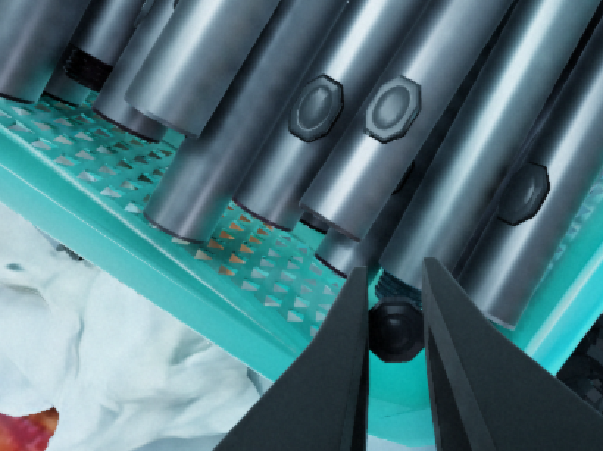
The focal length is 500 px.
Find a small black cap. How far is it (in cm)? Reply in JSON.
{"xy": [387, 344], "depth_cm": 11.4}
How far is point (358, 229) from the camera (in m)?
0.167
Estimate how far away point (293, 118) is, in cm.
17.4
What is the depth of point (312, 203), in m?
0.166
